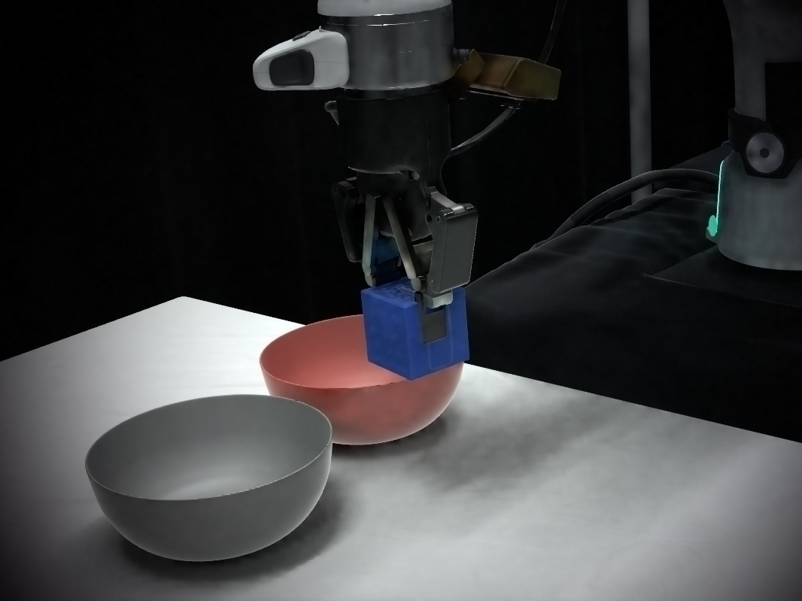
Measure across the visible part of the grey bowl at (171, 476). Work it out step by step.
Actual span ≈ 15.7 cm
Edge pixels: (95, 497), (330, 458)
Apparent span = √((330 - 95)² + (497 - 458)²) = 238 px
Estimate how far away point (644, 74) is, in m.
2.333
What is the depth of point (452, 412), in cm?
106.3
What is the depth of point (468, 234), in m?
0.822
